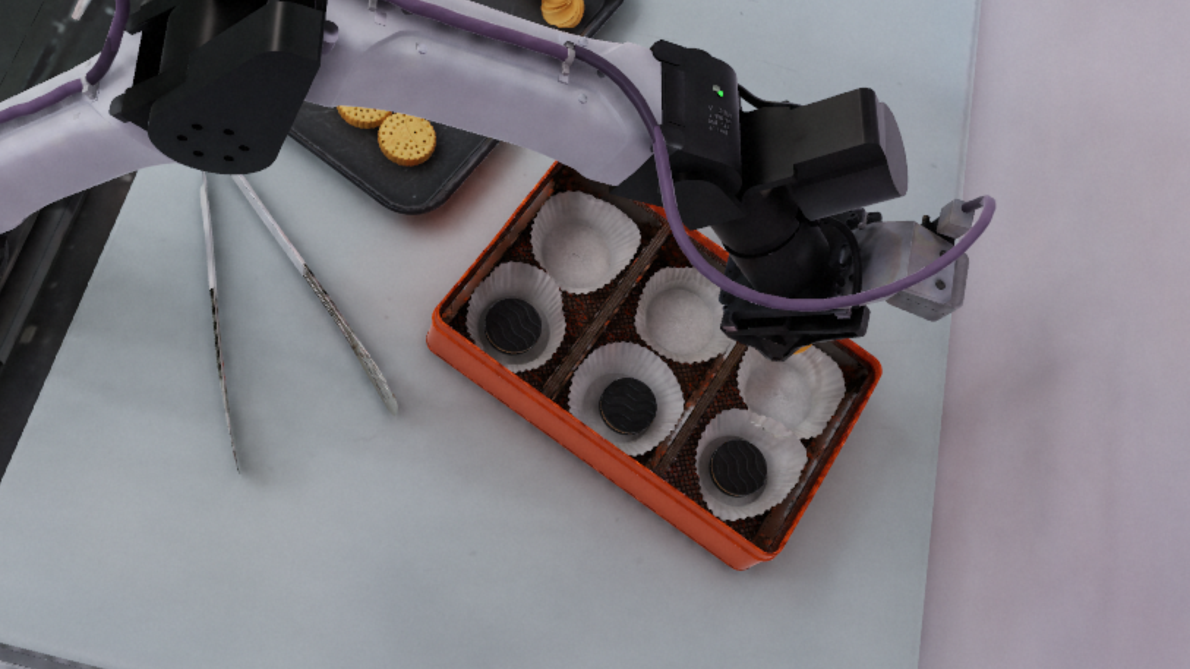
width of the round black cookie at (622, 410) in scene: 1.8 in
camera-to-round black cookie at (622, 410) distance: 32.4 in
